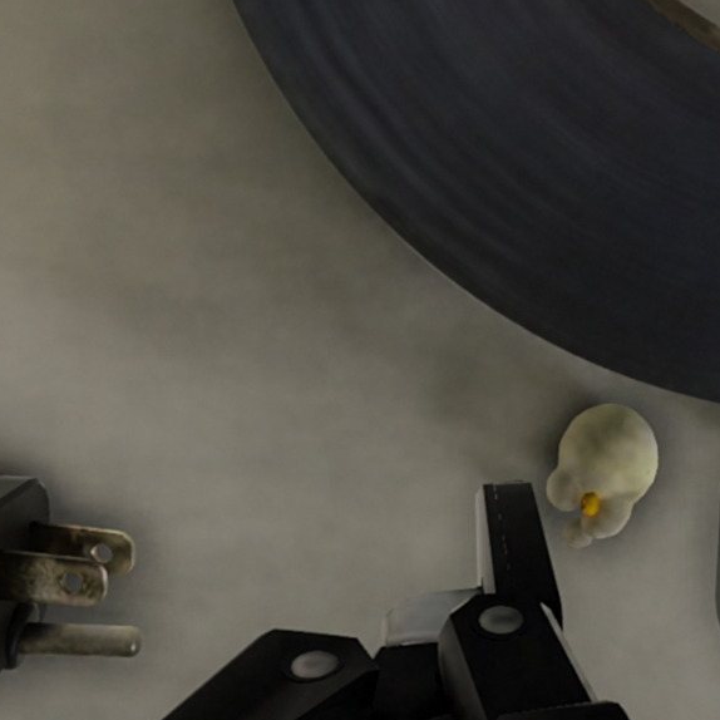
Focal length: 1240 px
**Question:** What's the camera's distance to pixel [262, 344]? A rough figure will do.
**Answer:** That's 19cm.

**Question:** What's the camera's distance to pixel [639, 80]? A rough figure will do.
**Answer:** That's 13cm.

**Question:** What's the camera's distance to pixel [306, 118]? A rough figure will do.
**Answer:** That's 14cm.

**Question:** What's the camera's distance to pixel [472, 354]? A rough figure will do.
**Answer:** That's 19cm.

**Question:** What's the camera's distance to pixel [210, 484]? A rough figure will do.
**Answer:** That's 20cm.

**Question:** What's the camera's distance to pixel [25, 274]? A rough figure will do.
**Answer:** That's 20cm.

